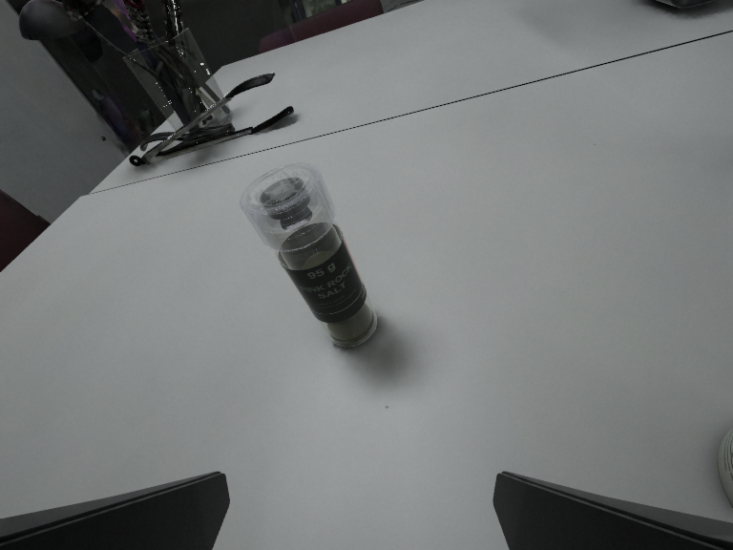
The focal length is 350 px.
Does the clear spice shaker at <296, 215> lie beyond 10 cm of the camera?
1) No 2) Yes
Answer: 2
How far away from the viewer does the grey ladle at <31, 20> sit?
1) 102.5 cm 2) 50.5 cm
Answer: 2
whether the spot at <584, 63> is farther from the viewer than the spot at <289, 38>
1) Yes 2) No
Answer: 2
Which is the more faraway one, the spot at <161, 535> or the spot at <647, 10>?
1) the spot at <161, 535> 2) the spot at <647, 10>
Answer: 2
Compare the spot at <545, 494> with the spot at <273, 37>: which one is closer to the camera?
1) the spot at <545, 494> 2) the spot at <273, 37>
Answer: 1
